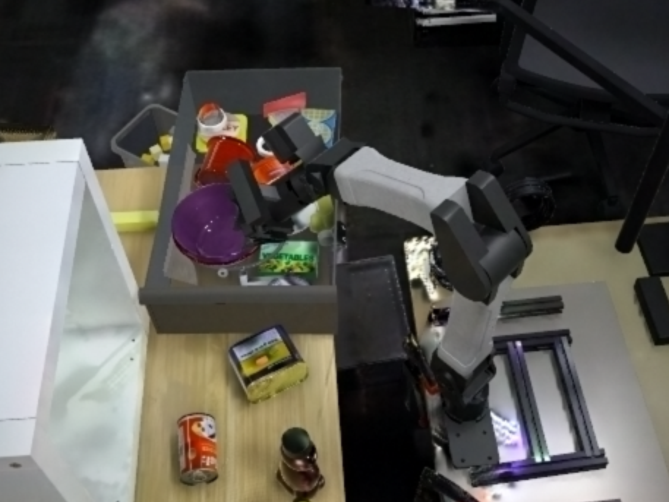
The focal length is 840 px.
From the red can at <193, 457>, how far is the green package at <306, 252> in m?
0.40 meters
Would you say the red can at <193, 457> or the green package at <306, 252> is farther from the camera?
The green package
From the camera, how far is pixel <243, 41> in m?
3.08 meters
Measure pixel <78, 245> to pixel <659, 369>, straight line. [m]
0.92 meters
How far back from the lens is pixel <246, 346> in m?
1.26 meters
